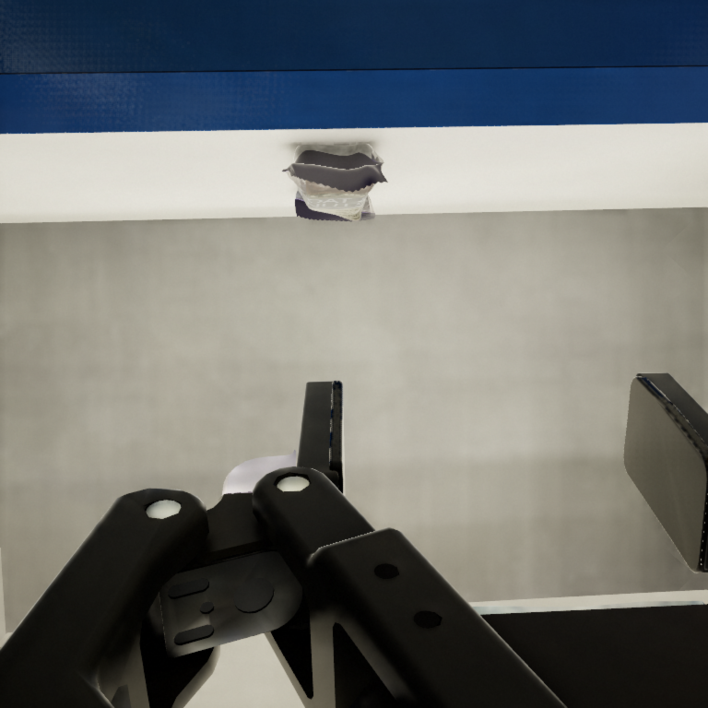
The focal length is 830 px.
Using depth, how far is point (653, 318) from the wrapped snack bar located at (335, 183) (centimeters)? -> 41.8 cm or so.
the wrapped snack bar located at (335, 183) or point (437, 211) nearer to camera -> It's the wrapped snack bar located at (335, 183).
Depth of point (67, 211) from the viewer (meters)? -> Close to 0.553 m.
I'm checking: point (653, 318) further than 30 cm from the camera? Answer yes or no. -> yes
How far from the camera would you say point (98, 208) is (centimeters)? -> Maybe 54.2 cm.
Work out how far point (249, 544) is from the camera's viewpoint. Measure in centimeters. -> 11.6 cm, roughly.
